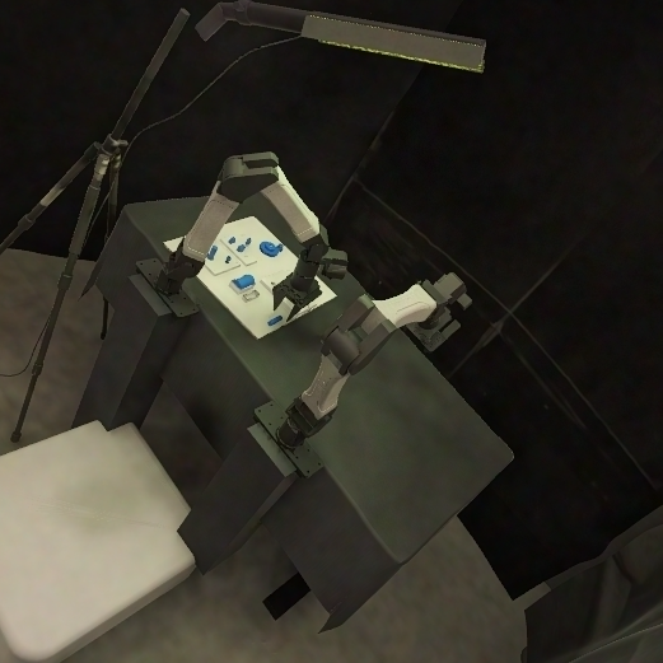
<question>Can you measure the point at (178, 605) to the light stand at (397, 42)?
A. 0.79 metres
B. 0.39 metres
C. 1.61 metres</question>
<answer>C</answer>
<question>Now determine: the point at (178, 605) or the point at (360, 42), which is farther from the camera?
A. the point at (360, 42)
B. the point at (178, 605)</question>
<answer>B</answer>
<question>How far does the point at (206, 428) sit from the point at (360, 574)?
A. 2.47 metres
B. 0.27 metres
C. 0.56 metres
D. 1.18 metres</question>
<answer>C</answer>
